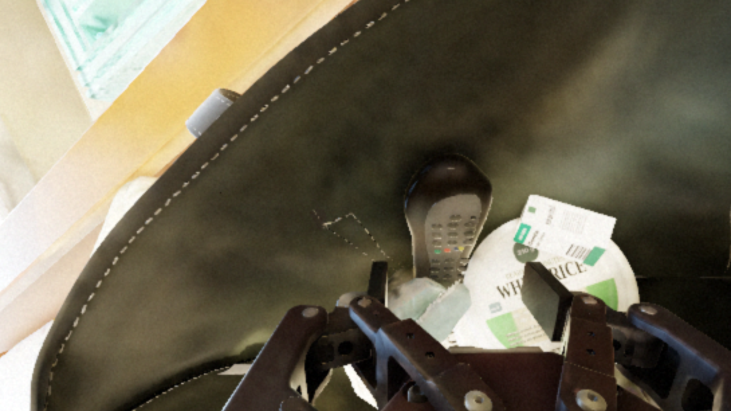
true length of the white carton at (543, 233): 0.068 meters
the white carton at (543, 233) width: 0.041 meters
the white carton at (543, 233) camera distance: 0.262 meters
estimated depth of the remote control at (433, 211): 0.230 meters
Euclidean distance the white carton at (543, 233) to the remote control at (433, 211): 0.096 meters
